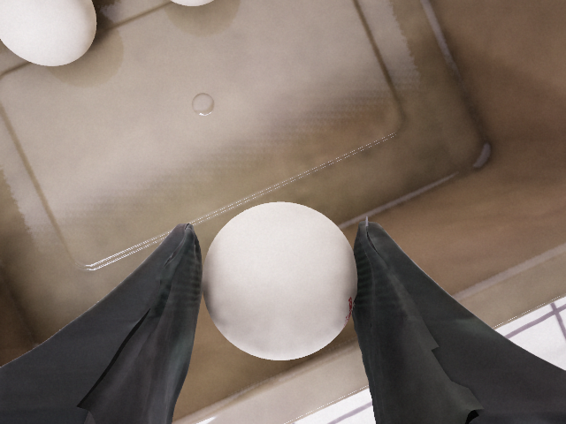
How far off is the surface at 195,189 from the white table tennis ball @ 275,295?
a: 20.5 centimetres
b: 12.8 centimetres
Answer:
b
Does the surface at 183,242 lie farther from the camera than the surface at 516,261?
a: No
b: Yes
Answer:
a
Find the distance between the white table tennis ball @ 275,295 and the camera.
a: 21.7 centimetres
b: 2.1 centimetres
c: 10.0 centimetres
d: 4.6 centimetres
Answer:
c
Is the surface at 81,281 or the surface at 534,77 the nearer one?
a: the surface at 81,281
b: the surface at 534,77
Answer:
b
